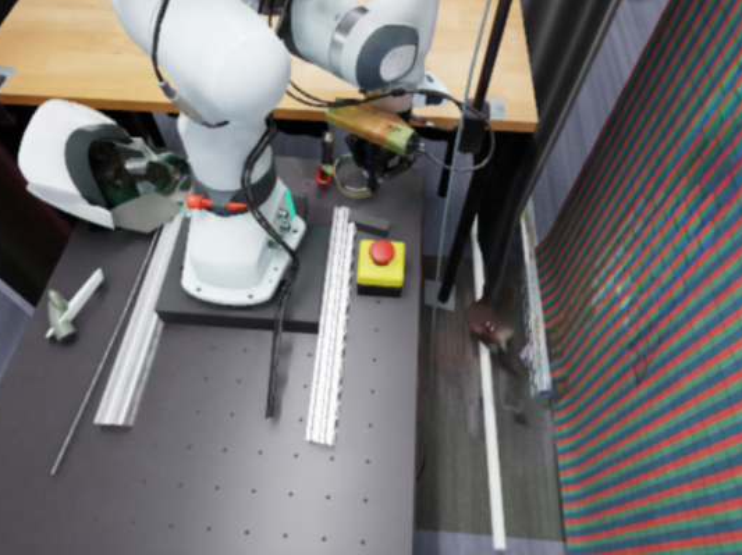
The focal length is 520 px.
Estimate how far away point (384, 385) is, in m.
0.773
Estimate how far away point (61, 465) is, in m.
0.714
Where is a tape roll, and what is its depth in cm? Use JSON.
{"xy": [348, 191], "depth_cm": 92.4}
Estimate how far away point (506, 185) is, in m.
1.397
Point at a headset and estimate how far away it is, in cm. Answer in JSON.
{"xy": [77, 191], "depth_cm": 78.1}
